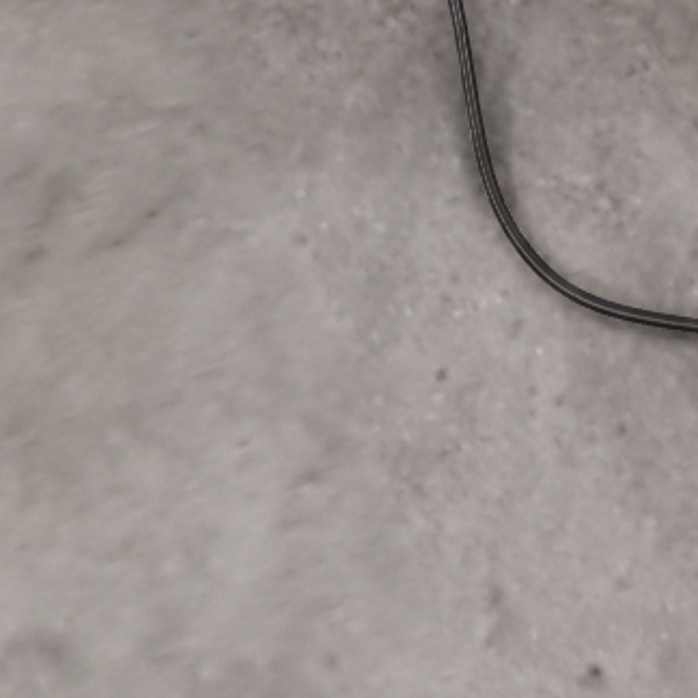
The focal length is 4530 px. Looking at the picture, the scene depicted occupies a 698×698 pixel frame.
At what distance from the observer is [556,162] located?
5.967ft

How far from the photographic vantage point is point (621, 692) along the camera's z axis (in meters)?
1.72

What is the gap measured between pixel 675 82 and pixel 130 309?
23.8 cm

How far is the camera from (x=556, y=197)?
1812 mm

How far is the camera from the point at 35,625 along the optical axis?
1.76m

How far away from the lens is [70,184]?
1.83m

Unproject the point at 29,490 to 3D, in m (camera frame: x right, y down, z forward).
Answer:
(-0.126, 0.055, 1.779)

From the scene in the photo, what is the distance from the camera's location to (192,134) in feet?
6.03

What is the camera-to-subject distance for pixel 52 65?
185.6cm

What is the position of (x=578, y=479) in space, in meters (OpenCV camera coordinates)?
(0.089, 0.051, 1.762)

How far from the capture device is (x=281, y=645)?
1.74 metres

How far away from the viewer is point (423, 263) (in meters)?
1.80

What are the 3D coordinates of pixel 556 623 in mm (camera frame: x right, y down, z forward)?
(80, 106, 1738)
